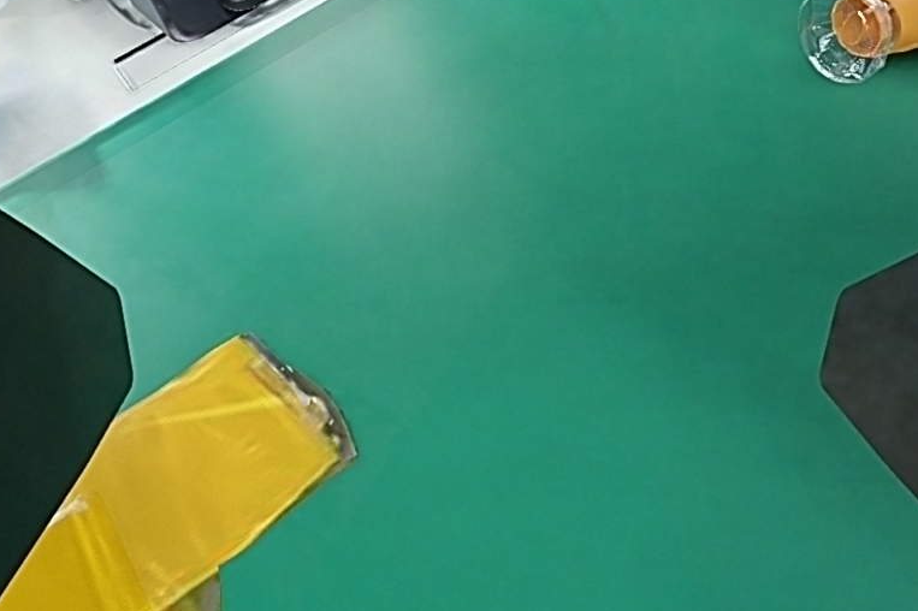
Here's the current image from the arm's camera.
Seen from the wrist camera, pixel (x=214, y=603) sits off the gripper axis vertically, at 26.3 centimeters down.
The gripper is lined up with pixel (x=96, y=607) once it moves 15.9 centimeters to the left and 27.3 centimeters down.
In its own frame, the gripper should go toward pixel (x=92, y=552) by 17.1 centimeters to the left and 26.6 centimeters down.
Taken left-right from the claw, pixel (x=214, y=603) is located 10.0 centimeters to the left.
The depth of pixel (x=214, y=603) is 36.7 centimeters.
In the gripper's forward direction, the gap from the tips to pixel (x=92, y=552) measures 23.0 centimeters.
